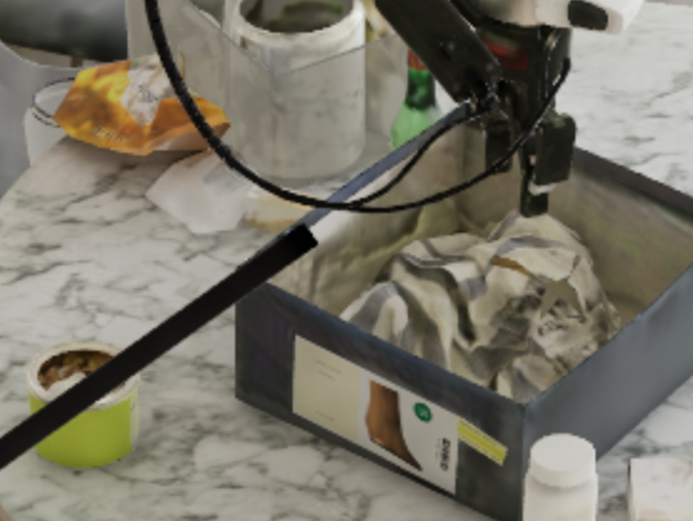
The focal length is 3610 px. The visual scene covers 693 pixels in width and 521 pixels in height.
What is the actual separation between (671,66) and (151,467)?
2.449 ft

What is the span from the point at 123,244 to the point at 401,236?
0.235 metres

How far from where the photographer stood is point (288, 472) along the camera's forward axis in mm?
2734

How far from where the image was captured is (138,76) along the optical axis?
10.132 ft

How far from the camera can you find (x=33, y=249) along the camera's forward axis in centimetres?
297.6

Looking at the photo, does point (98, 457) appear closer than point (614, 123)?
Yes

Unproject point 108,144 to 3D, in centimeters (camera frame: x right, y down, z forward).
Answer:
(-20.1, -9.8, 305.1)

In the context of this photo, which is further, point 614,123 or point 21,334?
point 614,123

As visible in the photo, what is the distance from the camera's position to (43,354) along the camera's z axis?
2.750 m

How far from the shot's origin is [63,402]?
209.7 centimetres

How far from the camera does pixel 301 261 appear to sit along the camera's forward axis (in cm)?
281.8

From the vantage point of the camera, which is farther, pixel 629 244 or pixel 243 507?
pixel 629 244

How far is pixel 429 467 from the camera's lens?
8.889 feet

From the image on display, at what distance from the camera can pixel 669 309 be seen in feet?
9.038

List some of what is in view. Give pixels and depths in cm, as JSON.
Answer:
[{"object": "cylindrical container", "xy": [333, 16], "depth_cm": 308.8}, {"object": "white plastic bottle", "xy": [561, 519], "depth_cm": 260.4}]

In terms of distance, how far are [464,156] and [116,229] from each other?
296 millimetres

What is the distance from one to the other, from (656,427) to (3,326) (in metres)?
0.528

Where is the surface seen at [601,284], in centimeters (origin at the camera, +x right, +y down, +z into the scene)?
(20.8, 1.9, 293.9)
